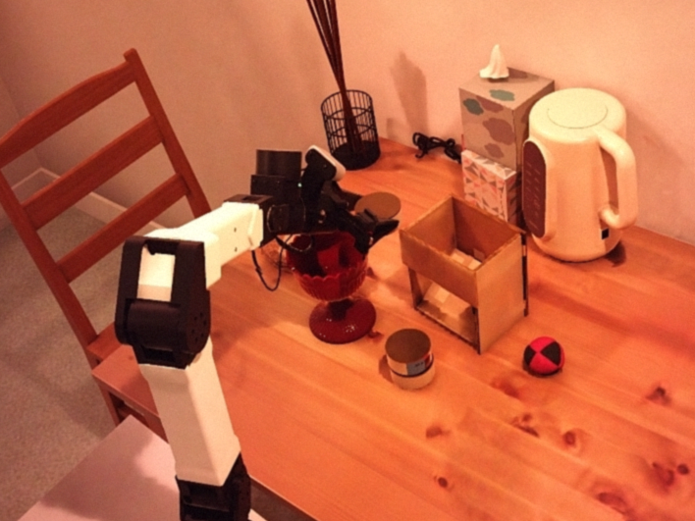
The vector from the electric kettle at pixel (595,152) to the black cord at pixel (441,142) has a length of 44 centimeters.
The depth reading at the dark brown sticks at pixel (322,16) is 172 centimeters.
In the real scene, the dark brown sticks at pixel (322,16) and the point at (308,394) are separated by 68 centimeters, point to point.
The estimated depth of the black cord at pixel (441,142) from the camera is 183 centimeters.
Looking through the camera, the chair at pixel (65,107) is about 193 centimeters away.
